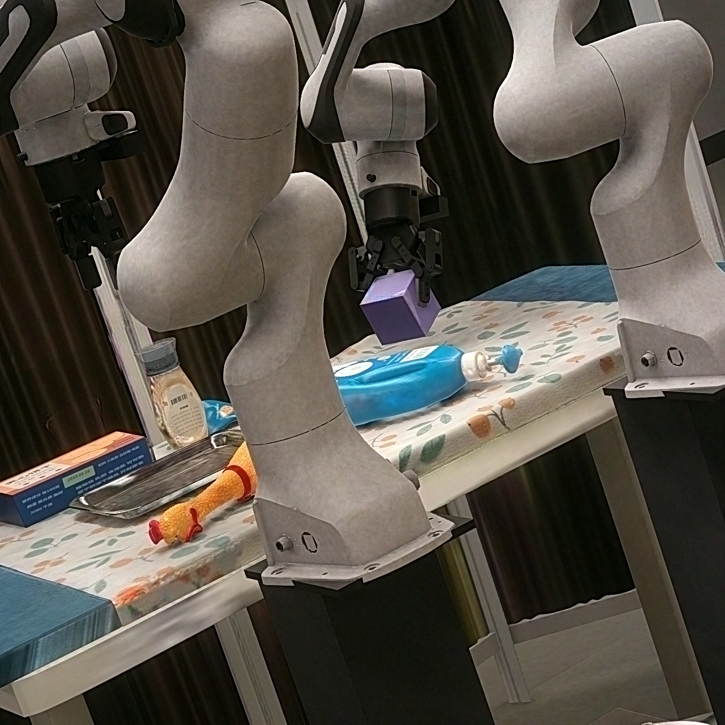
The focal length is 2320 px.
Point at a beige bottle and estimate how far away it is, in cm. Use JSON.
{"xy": [190, 427], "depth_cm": 310.2}
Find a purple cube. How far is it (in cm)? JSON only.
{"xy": [393, 306], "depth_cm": 311.1}
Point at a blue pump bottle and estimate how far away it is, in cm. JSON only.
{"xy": [371, 382], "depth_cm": 291.7}
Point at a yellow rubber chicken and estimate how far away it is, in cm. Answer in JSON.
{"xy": [184, 525], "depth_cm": 266.8}
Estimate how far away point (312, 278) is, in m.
2.361
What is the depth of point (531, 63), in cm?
256.3
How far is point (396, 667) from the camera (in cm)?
239.9
